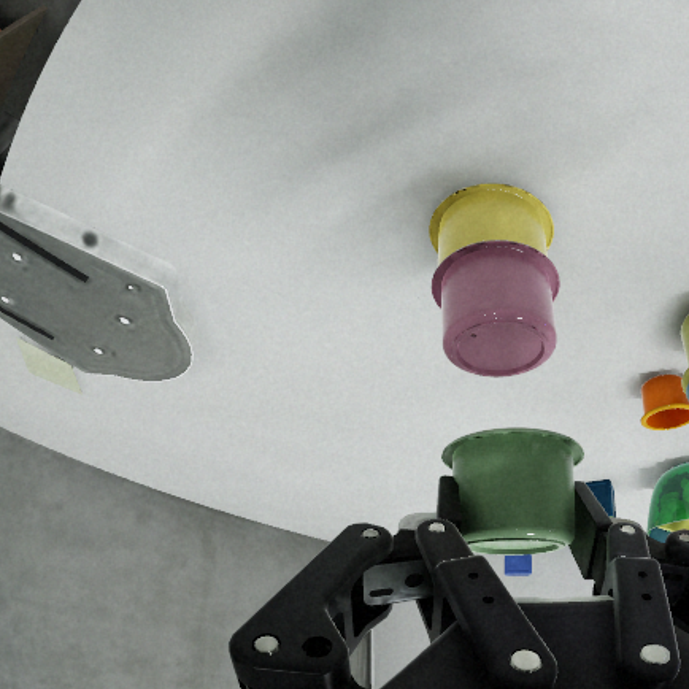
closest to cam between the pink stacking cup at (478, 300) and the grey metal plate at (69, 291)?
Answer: the pink stacking cup
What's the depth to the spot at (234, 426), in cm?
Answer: 50.7 cm
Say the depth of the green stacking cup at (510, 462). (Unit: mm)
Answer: 131 mm
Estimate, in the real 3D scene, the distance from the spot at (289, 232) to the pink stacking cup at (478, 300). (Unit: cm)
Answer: 12.5 cm
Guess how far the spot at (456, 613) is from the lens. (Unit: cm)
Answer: 7.4 cm
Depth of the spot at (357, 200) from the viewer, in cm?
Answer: 22.1 cm
